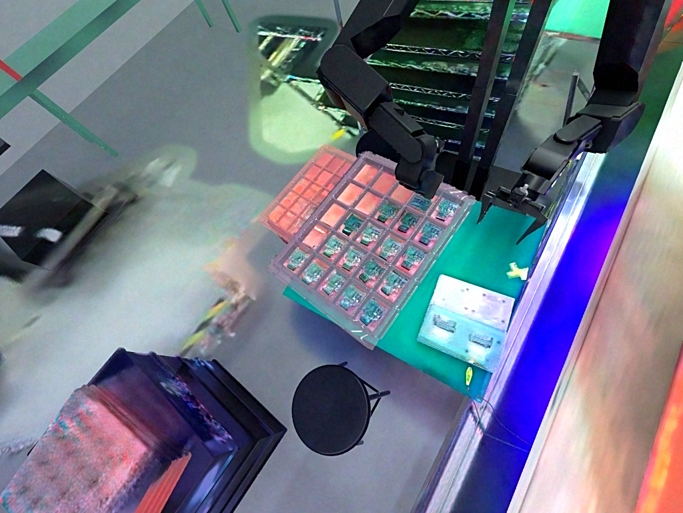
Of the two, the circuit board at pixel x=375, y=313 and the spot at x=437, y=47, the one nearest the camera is the circuit board at pixel x=375, y=313.
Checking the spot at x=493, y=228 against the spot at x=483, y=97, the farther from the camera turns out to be the spot at x=483, y=97.
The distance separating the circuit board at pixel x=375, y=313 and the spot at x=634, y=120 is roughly 80 cm.
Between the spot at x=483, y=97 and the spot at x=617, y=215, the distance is 54 cm.
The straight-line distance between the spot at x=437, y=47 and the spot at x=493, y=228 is 103 cm.
